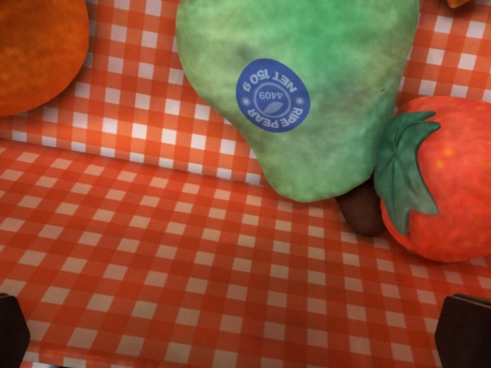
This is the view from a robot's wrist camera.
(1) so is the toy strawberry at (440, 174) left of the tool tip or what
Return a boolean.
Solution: False
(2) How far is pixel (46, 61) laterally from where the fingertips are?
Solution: 5.8cm to the left
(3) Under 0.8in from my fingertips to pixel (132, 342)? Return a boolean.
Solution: False
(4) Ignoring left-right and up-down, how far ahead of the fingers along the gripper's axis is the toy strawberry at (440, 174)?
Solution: 5.8cm
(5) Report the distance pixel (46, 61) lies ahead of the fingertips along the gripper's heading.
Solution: 9.1cm
